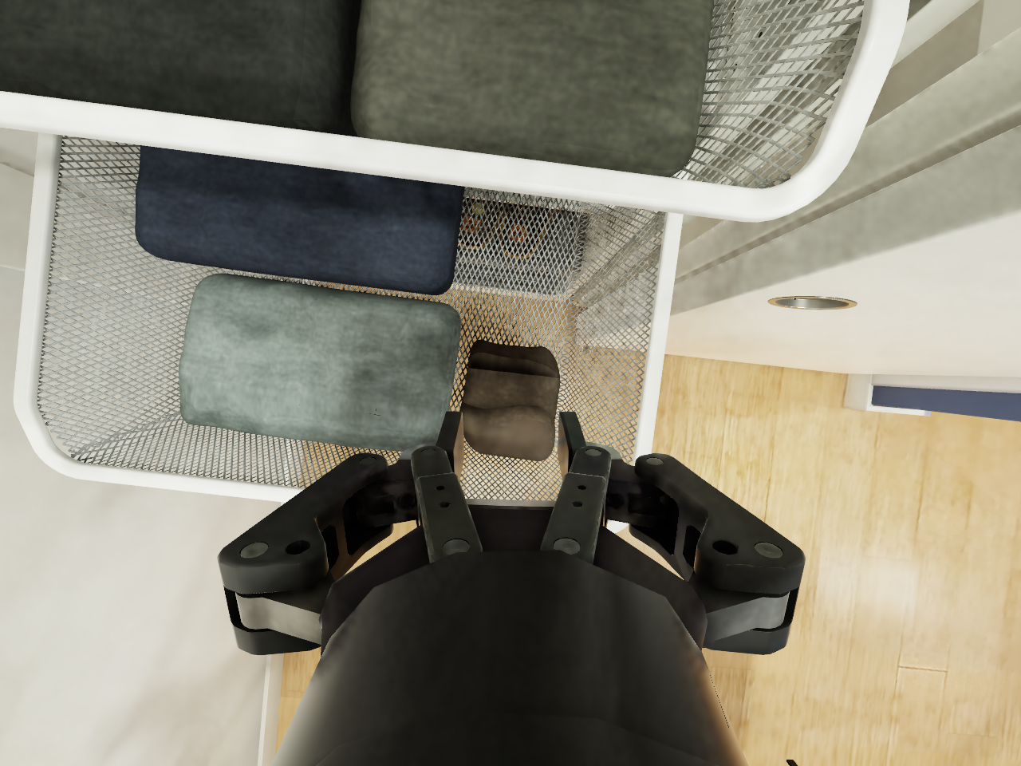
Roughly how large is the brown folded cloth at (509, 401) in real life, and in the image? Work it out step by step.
Physical size ≈ 10.7 cm
Endpoints: (503, 457), (516, 345)
Size in the image = √((516 - 503)² + (457 - 345)²) = 113 px
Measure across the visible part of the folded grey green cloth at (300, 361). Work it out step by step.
Physical size ≈ 23.1 cm
Endpoints: (183, 346), (453, 382)
Size in the image = √((453 - 183)² + (382 - 346)²) = 272 px
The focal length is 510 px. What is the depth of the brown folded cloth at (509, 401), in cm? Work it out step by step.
Depth = focal length × physical size / size in the image = 510 × 10.7 / 113 = 48.3 cm
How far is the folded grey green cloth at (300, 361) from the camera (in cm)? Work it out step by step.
Depth = focal length × physical size / size in the image = 510 × 23.1 / 272 = 43.3 cm
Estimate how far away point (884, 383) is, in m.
1.23
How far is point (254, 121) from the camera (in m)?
0.23
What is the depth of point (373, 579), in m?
0.11
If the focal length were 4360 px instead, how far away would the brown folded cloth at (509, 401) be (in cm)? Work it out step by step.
Depth = focal length × physical size / size in the image = 4360 × 10.7 / 113 = 412.8 cm
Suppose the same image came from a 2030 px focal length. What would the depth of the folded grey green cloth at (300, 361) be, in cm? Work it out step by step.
Depth = focal length × physical size / size in the image = 2030 × 23.1 / 272 = 172.4 cm
